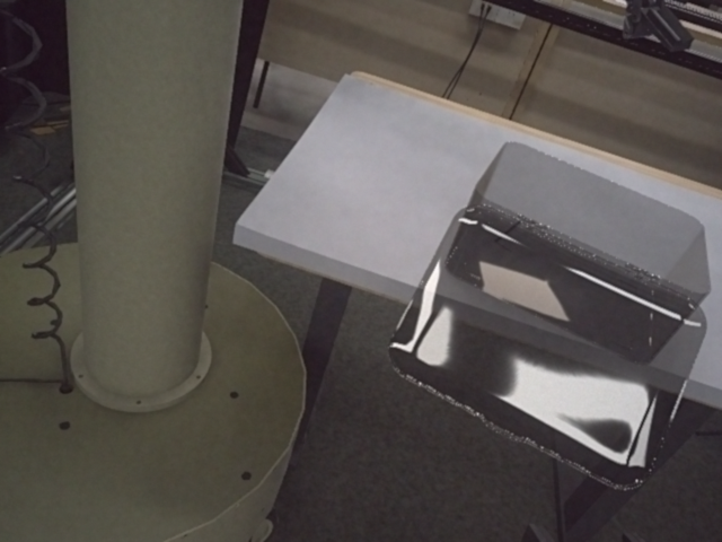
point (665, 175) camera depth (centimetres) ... 106.2
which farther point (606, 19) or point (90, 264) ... point (606, 19)
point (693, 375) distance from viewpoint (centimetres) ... 59.0
